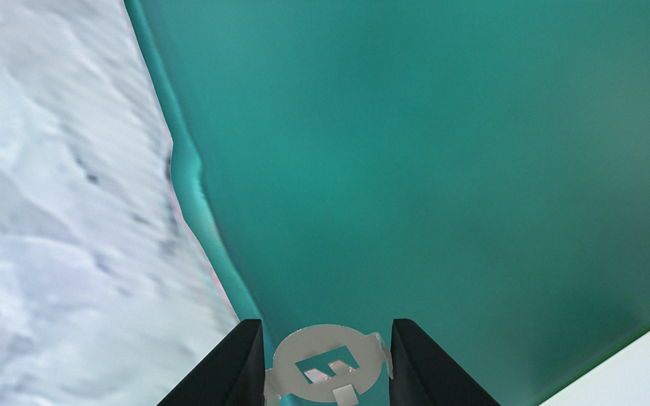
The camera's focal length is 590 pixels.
Operator: Tell me the distance between the camera and the point at 95,232. (Unit: mm) Format: JSON
Robot: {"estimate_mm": 156}
Operator: Where along the depth axis is the point at 55,309, counting from the camera? (Unit: mm) Format: JSON
Robot: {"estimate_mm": 145}
Operator: How far is the point at 128,203 from where the picture was taken? (Unit: mm) Format: JSON
Robot: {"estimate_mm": 164}
Operator: i need the depth for the point at 167,318
(Unit: mm) Format: JSON
Robot: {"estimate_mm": 170}
